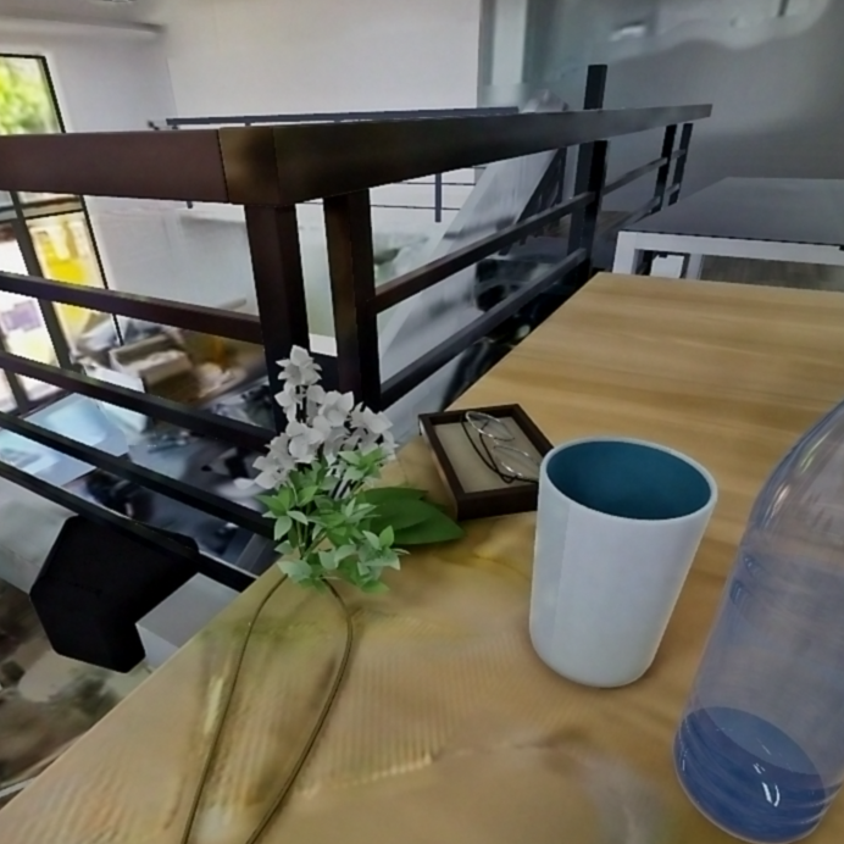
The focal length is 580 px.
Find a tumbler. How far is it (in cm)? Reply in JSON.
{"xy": [582, 610], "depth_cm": 28.4}
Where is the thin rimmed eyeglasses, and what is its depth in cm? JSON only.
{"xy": [525, 462], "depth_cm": 47.0}
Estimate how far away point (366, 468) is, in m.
0.344
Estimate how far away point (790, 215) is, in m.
1.725
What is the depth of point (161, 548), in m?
1.198
